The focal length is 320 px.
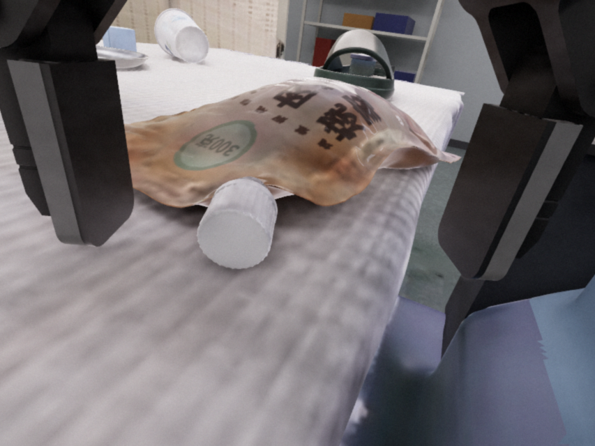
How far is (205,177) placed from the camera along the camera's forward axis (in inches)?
4.34

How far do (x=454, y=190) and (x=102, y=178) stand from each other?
0.282ft

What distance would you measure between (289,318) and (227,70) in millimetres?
517

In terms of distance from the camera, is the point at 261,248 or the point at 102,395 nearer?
the point at 102,395

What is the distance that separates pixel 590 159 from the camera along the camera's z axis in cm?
32.6

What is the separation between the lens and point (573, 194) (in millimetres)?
343

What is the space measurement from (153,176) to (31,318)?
6.1 centimetres

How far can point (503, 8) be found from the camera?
64 millimetres

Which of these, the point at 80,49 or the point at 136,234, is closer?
the point at 80,49

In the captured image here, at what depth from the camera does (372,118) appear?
0.144 metres

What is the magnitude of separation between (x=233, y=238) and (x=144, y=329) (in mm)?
28

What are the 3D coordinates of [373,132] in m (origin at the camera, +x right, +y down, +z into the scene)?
(0.033, -0.039, 0.140)

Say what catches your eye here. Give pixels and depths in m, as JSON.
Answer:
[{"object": "orange pouch", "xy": [313, 121], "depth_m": 0.131}, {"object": "white paper cup", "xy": [171, 34], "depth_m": 0.496}]

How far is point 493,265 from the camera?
7.2 cm

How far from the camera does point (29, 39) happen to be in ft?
0.170

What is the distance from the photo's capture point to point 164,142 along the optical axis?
0.131 meters

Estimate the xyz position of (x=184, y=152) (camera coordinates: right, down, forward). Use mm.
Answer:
(-44, -27, 124)
